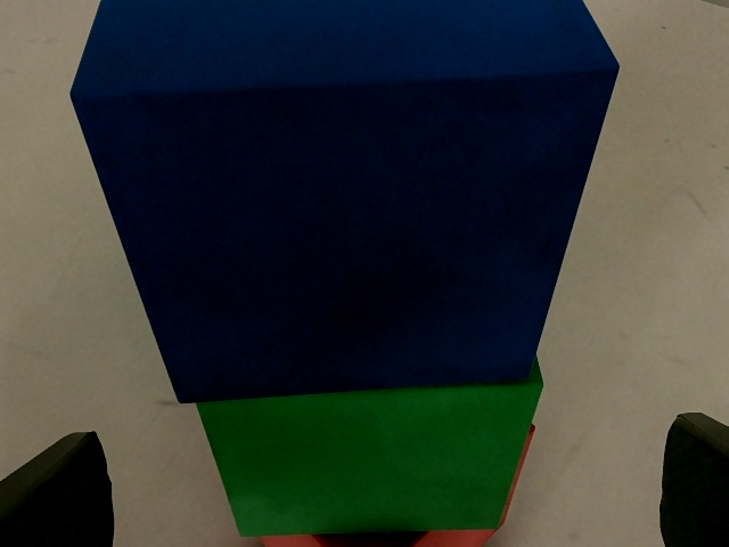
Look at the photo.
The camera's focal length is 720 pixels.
The camera sees the green cube @ (404, 487) at a depth of 0.124m.
In this image, the depth of the surface at (514, 543) is roughly 0.187m.
Of the surface at (230, 206) and the surface at (434, 487), nearest the camera position is the surface at (230, 206).
Of the two, the surface at (373, 360) and the surface at (493, 97), the farther is the surface at (373, 360).
